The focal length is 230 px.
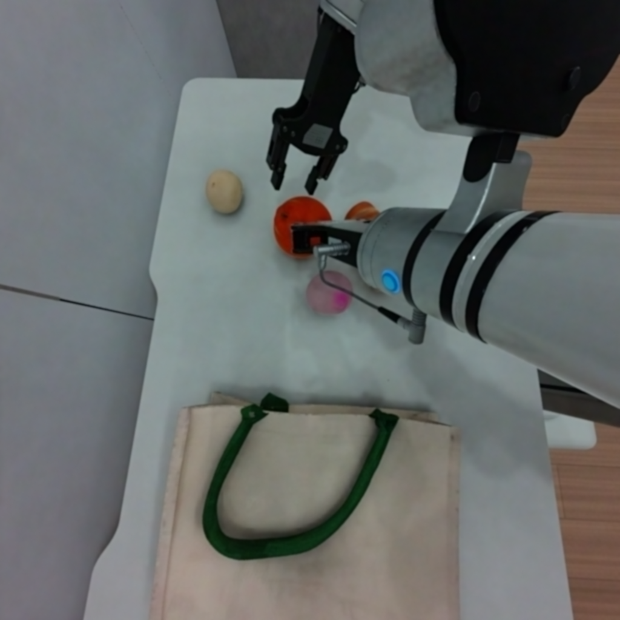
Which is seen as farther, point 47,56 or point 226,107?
point 226,107

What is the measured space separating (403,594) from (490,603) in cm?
14.0

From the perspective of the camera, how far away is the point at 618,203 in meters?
1.196

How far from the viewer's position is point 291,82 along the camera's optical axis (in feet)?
1.433

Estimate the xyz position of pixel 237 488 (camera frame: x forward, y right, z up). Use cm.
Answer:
(25.2, -8.1, -19.8)

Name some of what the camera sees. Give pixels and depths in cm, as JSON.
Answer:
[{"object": "beige round food", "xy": [216, 192], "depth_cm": 33.8}]

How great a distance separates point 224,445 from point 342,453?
0.134 m

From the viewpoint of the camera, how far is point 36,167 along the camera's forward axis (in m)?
0.218

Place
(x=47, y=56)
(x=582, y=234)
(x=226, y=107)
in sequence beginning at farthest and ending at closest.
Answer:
(x=226, y=107), (x=47, y=56), (x=582, y=234)

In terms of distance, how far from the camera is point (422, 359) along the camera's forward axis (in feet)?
1.097

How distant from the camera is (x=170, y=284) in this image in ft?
1.184

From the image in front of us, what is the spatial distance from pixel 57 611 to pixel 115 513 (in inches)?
3.40

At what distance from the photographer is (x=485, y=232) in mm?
89

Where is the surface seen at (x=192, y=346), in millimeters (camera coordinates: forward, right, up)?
(342, -176, -54)

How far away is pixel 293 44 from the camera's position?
2.183 ft

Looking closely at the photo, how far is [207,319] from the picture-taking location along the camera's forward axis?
349mm

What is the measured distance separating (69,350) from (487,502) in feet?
1.789
